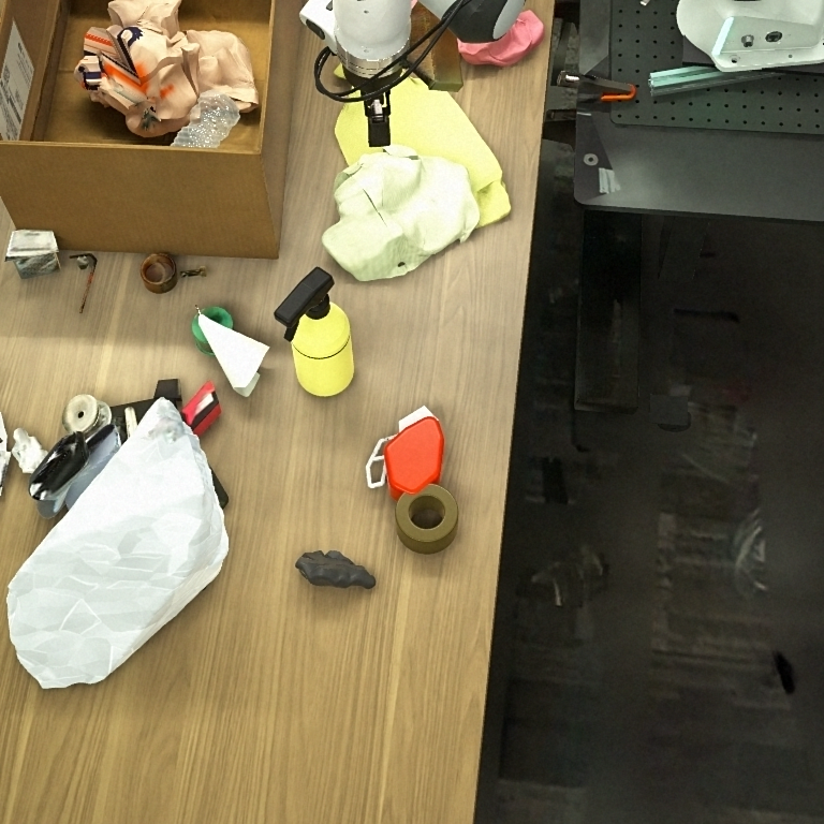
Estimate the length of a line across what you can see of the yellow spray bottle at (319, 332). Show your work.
Real size ~ 7.7 cm
Edge pixels: (291, 343), (348, 321)
Size in pixels = sqrt((348 - 291)**2 + (343 - 321)**2) = 61 px
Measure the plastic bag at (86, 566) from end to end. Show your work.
Real size ~ 32.0 cm
Edge pixels: (9, 636), (206, 459)
Size in pixels = sqrt((206 - 9)**2 + (636 - 459)**2) = 265 px
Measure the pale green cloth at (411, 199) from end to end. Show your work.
Real size ~ 23.5 cm
Edge pixels: (324, 247), (467, 169)
Size in pixels = sqrt((467 - 324)**2 + (247 - 169)**2) = 163 px
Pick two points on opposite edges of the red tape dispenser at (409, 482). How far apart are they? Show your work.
Real size ~ 16.5 cm
Edge pixels: (399, 428), (424, 554)
Size in pixels = sqrt((424 - 399)**2 + (554 - 428)**2) = 128 px
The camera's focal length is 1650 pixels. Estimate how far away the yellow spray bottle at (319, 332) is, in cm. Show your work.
Distance from the camera = focal length * real size / size in pixels = 1650 * 7.7 / 61 = 208.3 cm
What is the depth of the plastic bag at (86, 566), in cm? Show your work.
Distance from the camera = focal length * real size / size in pixels = 1650 * 32.0 / 265 = 199.2 cm
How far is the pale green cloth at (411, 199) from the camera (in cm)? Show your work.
Distance from the camera = focal length * real size / size in pixels = 1650 * 23.5 / 163 = 237.9 cm
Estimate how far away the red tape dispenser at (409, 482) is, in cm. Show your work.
Distance from the camera = focal length * real size / size in pixels = 1650 * 16.5 / 128 = 212.7 cm
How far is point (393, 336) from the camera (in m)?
2.223
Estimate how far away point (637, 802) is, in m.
2.641
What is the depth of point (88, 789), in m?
1.976
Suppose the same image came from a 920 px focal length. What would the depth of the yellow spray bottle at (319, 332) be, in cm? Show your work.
Distance from the camera = focal length * real size / size in pixels = 920 * 7.7 / 61 = 116.1 cm
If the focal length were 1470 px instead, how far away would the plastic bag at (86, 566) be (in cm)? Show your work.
Distance from the camera = focal length * real size / size in pixels = 1470 * 32.0 / 265 = 177.5 cm
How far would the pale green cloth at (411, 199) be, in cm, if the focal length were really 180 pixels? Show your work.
Distance from the camera = focal length * real size / size in pixels = 180 * 23.5 / 163 = 26.0 cm
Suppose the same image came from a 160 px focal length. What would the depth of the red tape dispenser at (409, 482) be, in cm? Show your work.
Distance from the camera = focal length * real size / size in pixels = 160 * 16.5 / 128 = 20.6 cm
